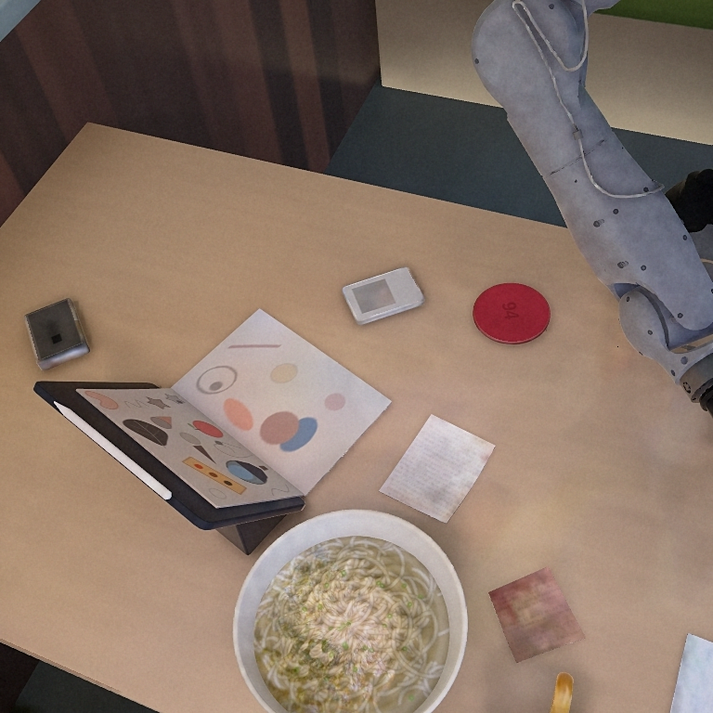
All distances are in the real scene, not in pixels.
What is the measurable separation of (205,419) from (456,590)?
0.373 meters

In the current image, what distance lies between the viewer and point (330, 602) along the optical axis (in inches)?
31.08

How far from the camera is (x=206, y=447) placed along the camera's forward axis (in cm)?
92.3

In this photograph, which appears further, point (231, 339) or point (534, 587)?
point (231, 339)

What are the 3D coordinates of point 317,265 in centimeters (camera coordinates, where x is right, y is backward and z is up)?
(-5.1, -112.8, 11.7)

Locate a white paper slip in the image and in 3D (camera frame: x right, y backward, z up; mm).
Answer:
(421, 473), at (70, -940, -125)

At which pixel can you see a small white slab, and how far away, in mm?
(361, 299), 1076 mm

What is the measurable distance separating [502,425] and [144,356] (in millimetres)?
440

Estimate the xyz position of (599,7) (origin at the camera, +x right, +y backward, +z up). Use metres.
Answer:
(0.228, -0.821, 0.328)

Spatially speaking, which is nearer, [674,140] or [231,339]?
[231,339]

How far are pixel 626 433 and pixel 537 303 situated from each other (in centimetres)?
19.7

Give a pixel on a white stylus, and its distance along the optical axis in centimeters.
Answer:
(147, 478), 79.3 centimeters

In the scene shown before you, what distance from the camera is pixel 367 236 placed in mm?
1150

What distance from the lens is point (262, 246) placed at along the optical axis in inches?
45.53

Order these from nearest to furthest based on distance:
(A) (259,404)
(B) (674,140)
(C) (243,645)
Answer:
(C) (243,645), (A) (259,404), (B) (674,140)

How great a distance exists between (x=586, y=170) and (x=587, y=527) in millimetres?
358

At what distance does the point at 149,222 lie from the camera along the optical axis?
120.2cm

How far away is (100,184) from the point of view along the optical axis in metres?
1.256

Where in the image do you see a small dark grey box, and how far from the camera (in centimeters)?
(66,341), 106.7 centimeters

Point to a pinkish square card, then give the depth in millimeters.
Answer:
(549,626), 834 millimeters

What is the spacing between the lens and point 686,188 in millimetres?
1650

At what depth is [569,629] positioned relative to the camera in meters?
0.830

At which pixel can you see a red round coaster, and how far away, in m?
(516, 317), 1.045 m
